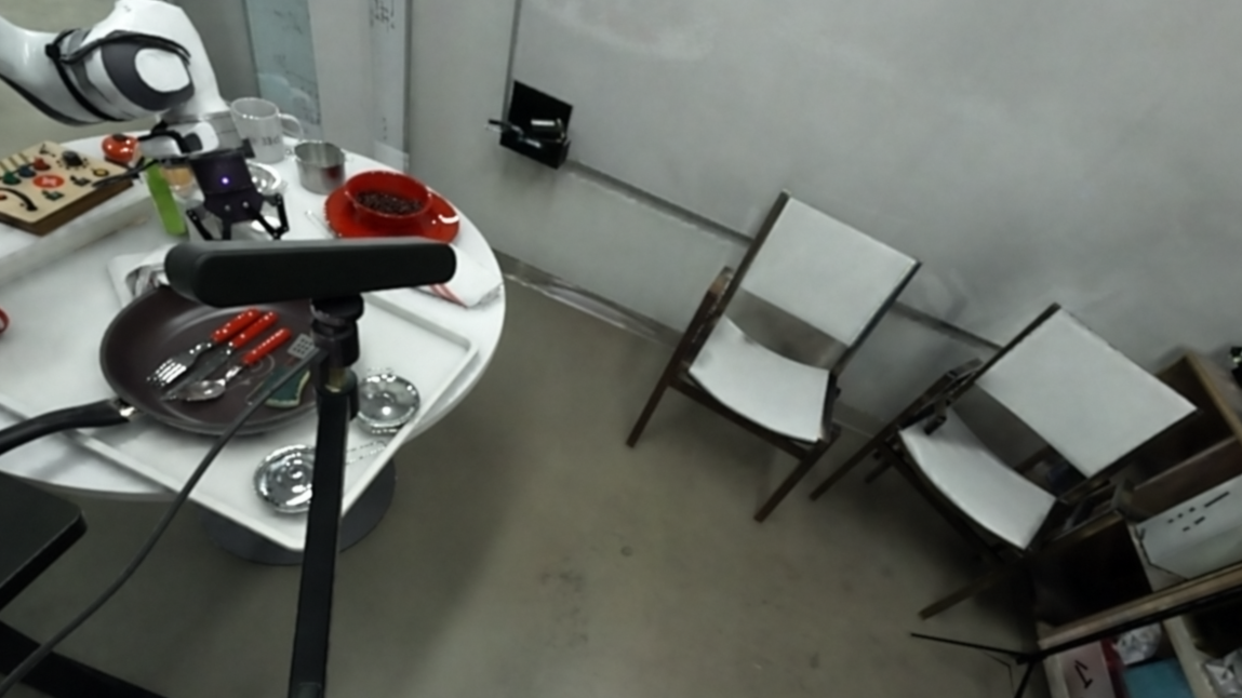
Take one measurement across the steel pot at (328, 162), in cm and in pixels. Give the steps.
Actual size ≈ 11.3 cm
Edge pixels: (307, 191), (324, 141)
Size in pixels = √((324 - 307)² + (191 - 141)²) = 53 px
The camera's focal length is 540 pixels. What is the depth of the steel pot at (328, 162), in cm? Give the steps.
Distance from the camera = focal length × actual size / size in pixels = 540 × 11.3 / 53 = 115.1 cm
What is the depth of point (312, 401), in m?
0.745
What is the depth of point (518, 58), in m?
1.669
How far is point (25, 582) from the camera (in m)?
0.449
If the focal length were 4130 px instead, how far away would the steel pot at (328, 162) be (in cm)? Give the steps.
Distance from the camera = focal length × actual size / size in pixels = 4130 × 11.3 / 53 = 880.5 cm
